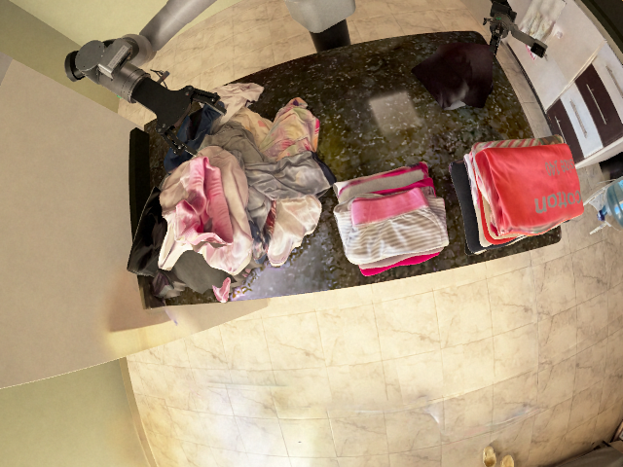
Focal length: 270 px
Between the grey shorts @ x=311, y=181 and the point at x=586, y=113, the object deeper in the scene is the point at x=586, y=113.
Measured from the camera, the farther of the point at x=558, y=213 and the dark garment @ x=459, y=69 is the dark garment @ x=459, y=69.
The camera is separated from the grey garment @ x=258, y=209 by 586 mm.
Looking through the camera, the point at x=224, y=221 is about 553 mm away.
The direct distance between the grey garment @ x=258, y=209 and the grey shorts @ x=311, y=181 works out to 149 mm.
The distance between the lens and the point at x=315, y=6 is 544 mm.
